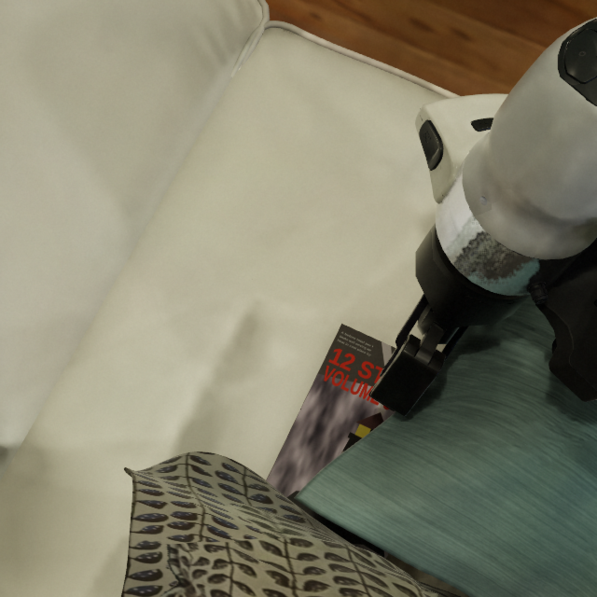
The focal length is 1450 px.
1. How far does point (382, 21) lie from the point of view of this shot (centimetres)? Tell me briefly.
176.9 centimetres.
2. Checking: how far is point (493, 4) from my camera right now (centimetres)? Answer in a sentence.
I'd say 179.0 centimetres.
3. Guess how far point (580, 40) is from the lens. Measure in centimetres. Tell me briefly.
73.3 centimetres.
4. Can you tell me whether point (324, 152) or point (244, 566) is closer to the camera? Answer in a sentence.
Point (244, 566) is closer.
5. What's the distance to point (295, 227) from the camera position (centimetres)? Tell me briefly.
Around 113.7 centimetres.
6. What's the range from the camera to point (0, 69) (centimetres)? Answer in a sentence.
I'd say 115.7 centimetres.
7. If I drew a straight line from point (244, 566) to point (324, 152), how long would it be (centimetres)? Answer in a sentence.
I'd say 44.9 centimetres.
